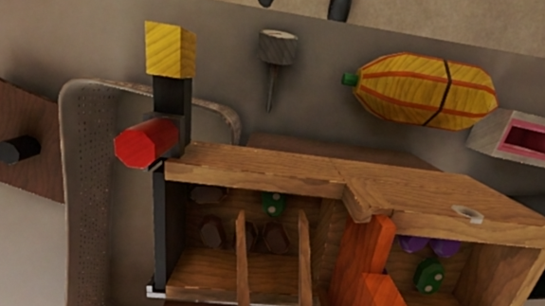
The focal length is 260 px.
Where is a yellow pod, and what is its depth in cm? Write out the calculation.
Position in the image: (416, 93)
Edge pixels: (342, 76), (443, 95)
Apparent size = √((443 - 342)² + (95 - 76)²) = 103 px
Real size ≈ 6.8 cm
Depth = focal length · real size / apparent size = 260 · 6.8 / 103 = 17.2 cm
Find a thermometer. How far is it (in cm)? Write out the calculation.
Position in the image: (270, 45)
Edge pixels: (266, 107), (279, 31)
Apparent size = √((279 - 266)² + (107 - 31)²) = 77 px
Real size ≈ 5.5 cm
Depth = focal length · real size / apparent size = 260 · 5.5 / 77 = 18.6 cm
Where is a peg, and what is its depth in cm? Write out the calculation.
Position in the image: (127, 148)
Edge pixels: (134, 126), (158, 157)
Apparent size = √((158 - 134)² + (157 - 126)²) = 39 px
Real size ≈ 1.4 cm
Depth = focal length · real size / apparent size = 260 · 1.4 / 39 = 9.3 cm
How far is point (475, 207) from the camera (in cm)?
12.1
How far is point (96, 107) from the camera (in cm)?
18.1
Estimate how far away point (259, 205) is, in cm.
16.6
